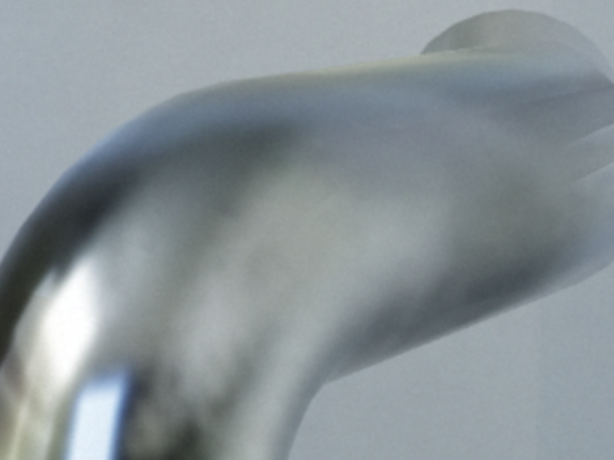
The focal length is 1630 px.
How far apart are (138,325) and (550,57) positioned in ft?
0.158

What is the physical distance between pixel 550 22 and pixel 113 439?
0.067 metres

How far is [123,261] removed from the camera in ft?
0.271

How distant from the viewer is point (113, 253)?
0.083 metres

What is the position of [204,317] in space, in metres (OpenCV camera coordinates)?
(-0.005, 0.004, 0.082)

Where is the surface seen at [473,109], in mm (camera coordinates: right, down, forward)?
(10, -8, 104)

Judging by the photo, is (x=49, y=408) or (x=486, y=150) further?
(x=486, y=150)

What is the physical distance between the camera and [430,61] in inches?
4.29

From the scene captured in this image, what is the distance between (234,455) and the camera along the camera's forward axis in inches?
3.28

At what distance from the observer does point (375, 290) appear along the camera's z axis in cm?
9.1

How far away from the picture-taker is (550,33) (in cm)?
12.7

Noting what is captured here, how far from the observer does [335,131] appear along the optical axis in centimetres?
9.2

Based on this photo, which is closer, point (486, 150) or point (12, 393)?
point (12, 393)

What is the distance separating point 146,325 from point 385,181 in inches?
0.72

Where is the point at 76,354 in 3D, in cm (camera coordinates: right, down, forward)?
(-1.1, 0.6, 8.1)

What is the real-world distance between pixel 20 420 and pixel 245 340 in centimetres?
1.2

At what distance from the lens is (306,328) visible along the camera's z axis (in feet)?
0.283

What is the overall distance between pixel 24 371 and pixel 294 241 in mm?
16

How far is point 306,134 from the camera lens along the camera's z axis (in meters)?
0.090

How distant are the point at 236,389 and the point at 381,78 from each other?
0.027 meters

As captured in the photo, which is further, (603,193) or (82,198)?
(603,193)
